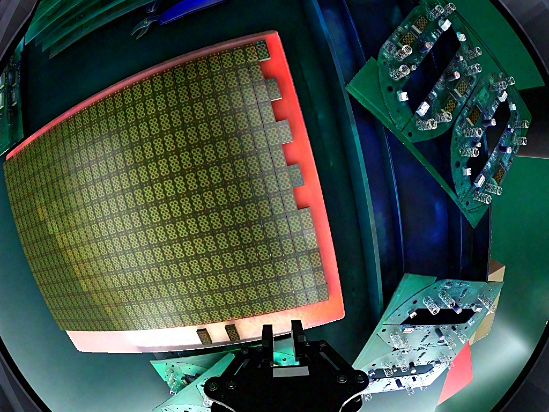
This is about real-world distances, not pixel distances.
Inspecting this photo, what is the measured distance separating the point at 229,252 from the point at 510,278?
1867mm

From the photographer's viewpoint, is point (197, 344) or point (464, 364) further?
point (464, 364)

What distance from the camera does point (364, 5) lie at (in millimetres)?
199

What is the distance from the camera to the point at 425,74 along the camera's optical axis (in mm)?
209

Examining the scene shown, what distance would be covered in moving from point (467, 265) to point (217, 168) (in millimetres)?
317

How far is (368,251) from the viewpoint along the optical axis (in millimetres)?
236

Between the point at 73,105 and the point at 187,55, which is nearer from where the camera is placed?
the point at 187,55

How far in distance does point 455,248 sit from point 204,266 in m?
0.268

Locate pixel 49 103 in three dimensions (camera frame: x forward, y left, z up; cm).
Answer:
(21.2, 27.8, 12.6)

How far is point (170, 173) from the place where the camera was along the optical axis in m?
0.206

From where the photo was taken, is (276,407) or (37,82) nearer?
(276,407)

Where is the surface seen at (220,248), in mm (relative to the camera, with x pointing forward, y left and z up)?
(219, 48, -37)

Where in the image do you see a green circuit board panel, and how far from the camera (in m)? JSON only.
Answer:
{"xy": [433, 339], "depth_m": 0.232}

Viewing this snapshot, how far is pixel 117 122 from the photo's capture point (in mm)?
197

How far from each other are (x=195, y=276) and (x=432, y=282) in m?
0.224

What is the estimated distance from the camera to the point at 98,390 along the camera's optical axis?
0.301m

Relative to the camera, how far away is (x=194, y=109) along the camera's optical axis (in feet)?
0.648

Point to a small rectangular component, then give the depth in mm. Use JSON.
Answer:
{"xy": [308, 233], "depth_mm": 219}

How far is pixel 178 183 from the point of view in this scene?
208 mm
